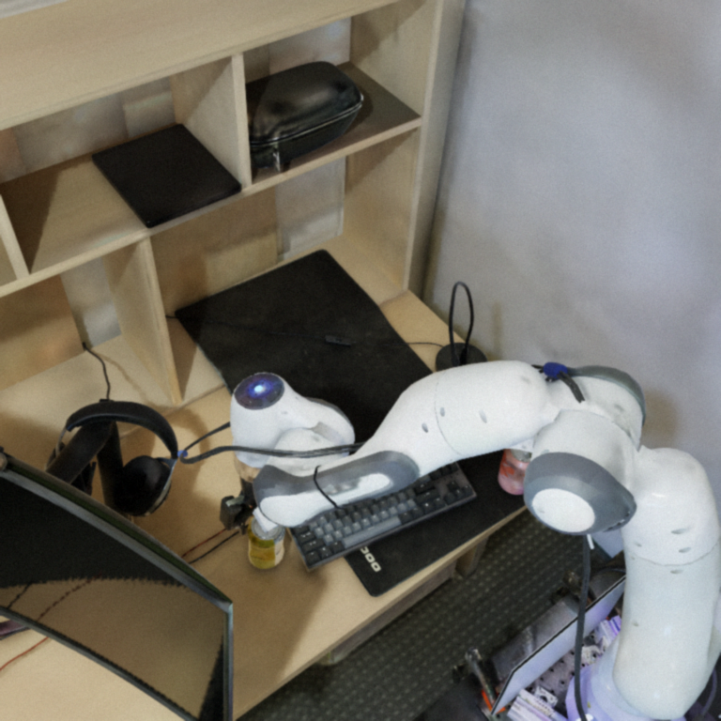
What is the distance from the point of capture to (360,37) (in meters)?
1.630

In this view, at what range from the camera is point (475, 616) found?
2275 millimetres

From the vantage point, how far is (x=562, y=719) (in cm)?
132.7

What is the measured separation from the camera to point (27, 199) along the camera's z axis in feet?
4.510

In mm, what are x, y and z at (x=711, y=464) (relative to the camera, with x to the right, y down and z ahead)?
(799, 236, 1887)

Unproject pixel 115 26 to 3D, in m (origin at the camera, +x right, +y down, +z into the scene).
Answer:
(-0.362, -0.493, 1.225)

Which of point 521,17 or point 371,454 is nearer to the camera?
point 371,454

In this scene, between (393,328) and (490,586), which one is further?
(490,586)

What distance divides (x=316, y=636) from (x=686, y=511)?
29.42 inches

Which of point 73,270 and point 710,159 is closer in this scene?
point 710,159

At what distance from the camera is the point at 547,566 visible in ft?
7.816

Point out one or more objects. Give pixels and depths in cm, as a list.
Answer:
- calibration board (524, 672): 126.2 cm
- black computer monitor (99, 562): 101.8 cm
- black case (303, 117): 140.4 cm
- black desk lamp (461, 351): 182.8 cm
- black headphones (136, 485): 143.7 cm

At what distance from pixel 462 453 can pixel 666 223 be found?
3.112ft

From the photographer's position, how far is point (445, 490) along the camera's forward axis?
5.238ft

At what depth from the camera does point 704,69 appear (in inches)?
57.76

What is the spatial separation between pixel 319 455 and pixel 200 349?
78.9 centimetres

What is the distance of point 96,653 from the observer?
123.6cm

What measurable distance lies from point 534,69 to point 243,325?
33.13 inches
